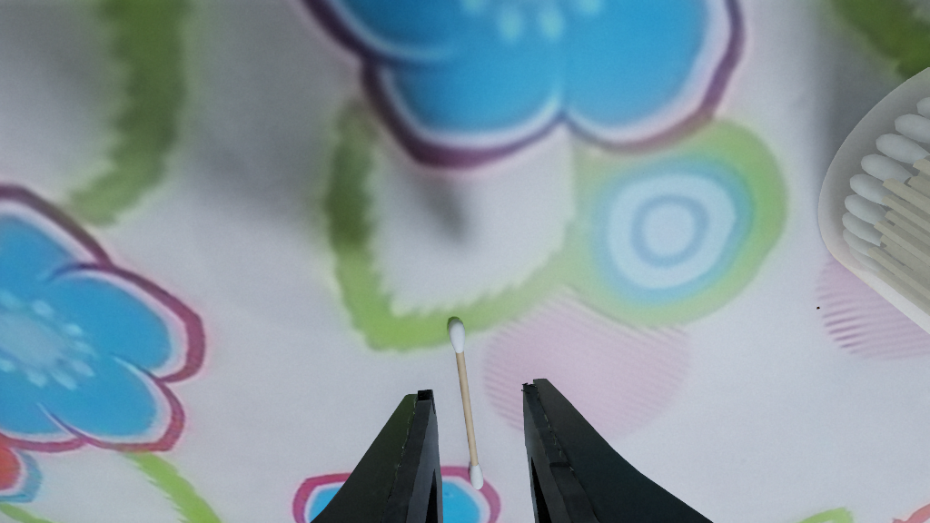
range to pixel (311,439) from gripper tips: 7 cm
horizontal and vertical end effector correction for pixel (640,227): right 4 cm; up 2 cm
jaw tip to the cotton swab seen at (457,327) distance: 3 cm
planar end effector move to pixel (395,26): left 1 cm; up 6 cm
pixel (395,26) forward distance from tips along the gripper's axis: 3 cm
